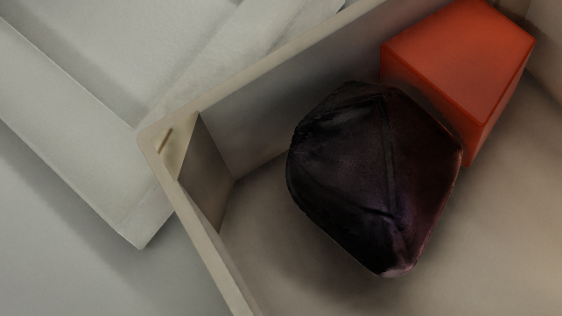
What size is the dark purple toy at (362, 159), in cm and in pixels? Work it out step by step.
Actual size ~ 5.2 cm
Edges: (309, 112), (435, 224)
Apparent size = sqrt((435 - 309)**2 + (224 - 112)**2) = 169 px
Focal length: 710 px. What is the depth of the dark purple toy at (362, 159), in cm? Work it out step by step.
Depth = focal length * actual size / apparent size = 710 * 5.2 / 169 = 21.8 cm
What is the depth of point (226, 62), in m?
0.24
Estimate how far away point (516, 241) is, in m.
0.23
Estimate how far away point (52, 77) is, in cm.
25.3
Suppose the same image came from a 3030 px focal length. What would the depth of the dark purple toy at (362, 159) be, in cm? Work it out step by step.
Depth = focal length * actual size / apparent size = 3030 * 5.2 / 169 = 93.2 cm
